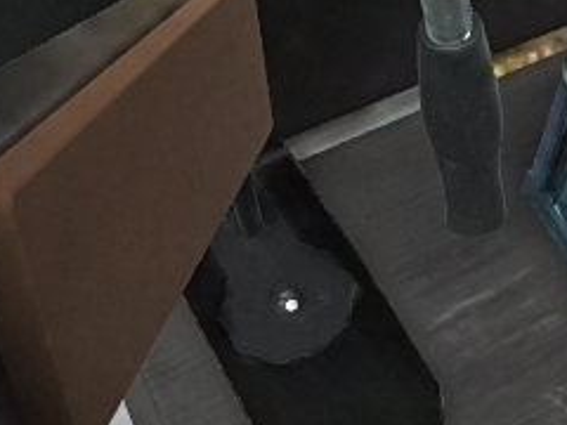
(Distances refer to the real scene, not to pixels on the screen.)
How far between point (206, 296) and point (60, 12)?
0.160 m

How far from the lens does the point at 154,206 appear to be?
2.73 inches

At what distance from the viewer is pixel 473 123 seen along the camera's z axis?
0.214m

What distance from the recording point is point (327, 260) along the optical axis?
0.418 meters

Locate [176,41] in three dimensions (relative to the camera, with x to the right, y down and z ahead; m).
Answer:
(-0.009, -0.015, 0.073)

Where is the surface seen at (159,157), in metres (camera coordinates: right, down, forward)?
(-0.009, -0.005, 0.070)

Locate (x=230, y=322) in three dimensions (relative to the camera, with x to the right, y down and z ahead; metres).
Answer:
(-0.021, 0.051, 0.411)

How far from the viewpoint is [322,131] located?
0.457 metres

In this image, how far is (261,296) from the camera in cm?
41.5

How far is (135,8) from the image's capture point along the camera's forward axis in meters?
0.080

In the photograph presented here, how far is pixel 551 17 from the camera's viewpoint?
1.494 feet

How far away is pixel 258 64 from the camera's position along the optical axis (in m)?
0.097

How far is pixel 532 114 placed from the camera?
1.474 ft
